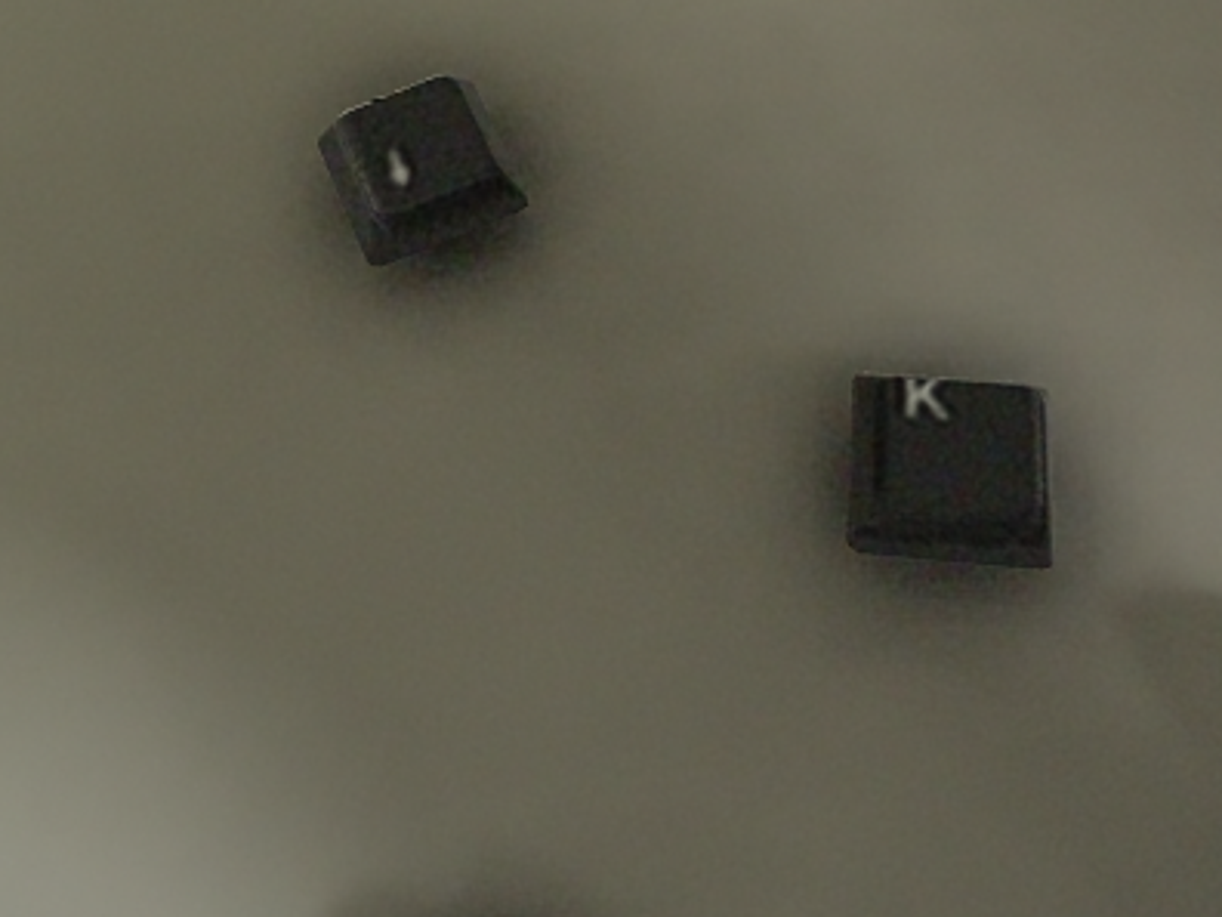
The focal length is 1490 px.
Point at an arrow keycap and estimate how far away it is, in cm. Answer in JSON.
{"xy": [418, 177], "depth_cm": 15.0}
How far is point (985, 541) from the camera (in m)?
0.13
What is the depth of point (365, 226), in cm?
15.1
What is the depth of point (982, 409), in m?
0.13
